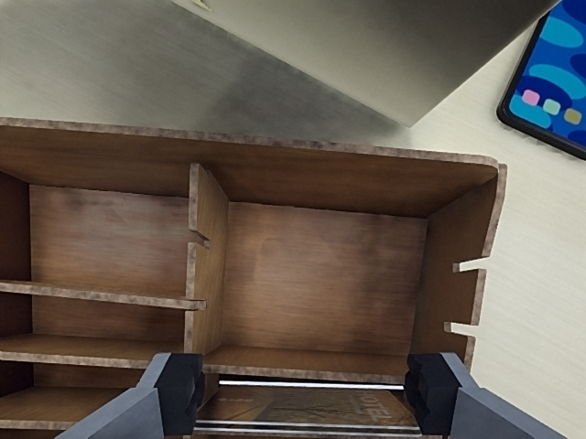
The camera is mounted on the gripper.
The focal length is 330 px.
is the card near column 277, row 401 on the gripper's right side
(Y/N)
N.
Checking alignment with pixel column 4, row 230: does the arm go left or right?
left
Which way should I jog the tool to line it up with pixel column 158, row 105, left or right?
From what I can see, left.
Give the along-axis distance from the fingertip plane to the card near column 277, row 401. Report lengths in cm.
Approx. 2 centimetres.
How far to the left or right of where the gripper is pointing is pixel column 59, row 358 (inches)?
Roughly 4 inches left for pixel column 59, row 358.
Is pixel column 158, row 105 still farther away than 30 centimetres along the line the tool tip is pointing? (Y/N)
N.
